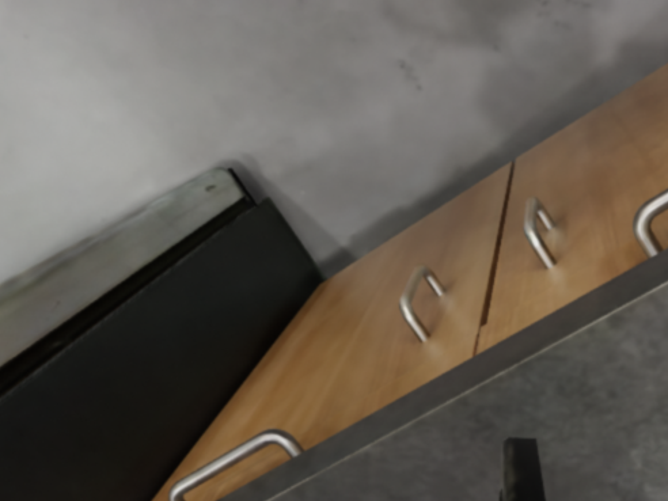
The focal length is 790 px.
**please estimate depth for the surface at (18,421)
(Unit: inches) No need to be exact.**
Maybe 26 in.

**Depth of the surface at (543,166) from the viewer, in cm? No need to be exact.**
89 cm.

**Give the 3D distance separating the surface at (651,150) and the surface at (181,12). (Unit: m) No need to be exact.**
It's about 0.79 m.

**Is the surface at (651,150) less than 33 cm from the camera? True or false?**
false

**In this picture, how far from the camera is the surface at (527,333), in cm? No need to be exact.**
It's about 37 cm away.

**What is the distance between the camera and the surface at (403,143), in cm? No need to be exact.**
Roughly 119 cm.

